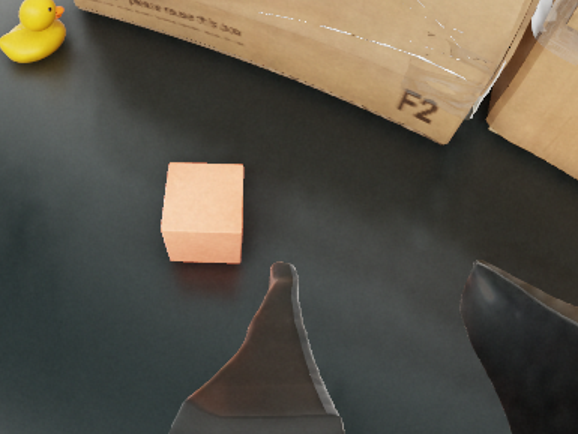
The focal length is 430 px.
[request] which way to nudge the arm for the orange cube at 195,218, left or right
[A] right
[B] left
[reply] B
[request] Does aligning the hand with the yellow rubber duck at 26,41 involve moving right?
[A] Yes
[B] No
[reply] B
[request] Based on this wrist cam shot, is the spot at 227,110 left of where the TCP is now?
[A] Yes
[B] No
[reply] A
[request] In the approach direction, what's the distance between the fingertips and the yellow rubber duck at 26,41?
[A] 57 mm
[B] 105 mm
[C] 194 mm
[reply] C
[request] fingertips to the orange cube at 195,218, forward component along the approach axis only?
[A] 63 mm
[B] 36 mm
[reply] A
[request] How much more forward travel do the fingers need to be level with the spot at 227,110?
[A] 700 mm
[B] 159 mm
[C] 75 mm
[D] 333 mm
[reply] B
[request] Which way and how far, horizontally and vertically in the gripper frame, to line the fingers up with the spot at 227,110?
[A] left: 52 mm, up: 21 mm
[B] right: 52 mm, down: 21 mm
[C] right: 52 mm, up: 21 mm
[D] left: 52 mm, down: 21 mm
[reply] A
